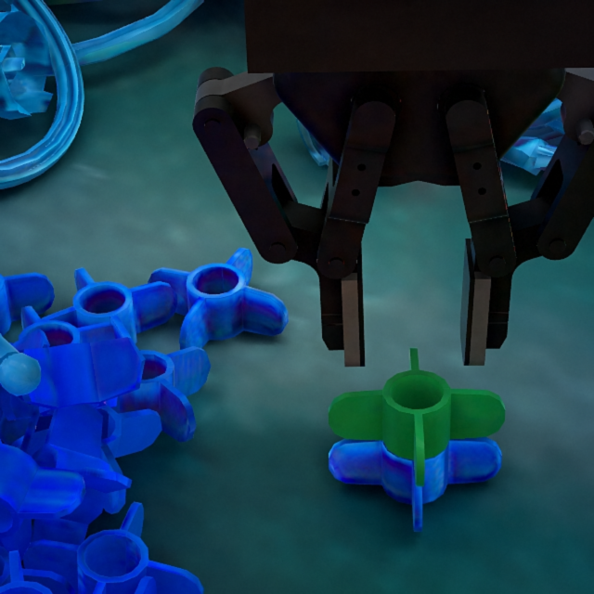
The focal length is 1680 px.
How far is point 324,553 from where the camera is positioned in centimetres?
53.2

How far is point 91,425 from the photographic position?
0.540 m

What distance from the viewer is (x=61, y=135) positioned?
71.9cm

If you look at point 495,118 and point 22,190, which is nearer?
point 495,118

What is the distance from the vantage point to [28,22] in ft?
2.390

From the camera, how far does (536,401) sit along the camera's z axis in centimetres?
58.7

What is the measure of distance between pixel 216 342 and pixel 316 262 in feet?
0.342

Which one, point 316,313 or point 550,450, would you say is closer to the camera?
point 550,450

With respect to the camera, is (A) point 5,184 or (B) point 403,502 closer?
(B) point 403,502

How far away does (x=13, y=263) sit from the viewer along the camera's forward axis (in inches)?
26.10

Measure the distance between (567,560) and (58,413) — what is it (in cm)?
16.7

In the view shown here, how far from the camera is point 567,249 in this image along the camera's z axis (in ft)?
1.687

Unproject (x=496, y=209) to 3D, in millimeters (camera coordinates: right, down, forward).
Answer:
(59, -26, 500)

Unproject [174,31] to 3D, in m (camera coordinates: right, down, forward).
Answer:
(-0.059, -0.129, 0.812)

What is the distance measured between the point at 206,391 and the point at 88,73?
23.9 cm

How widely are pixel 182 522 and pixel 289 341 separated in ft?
0.324

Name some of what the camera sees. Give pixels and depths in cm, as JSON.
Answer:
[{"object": "blue connector", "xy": [207, 294], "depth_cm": 60.9}]

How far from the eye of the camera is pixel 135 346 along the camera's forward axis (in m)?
0.533
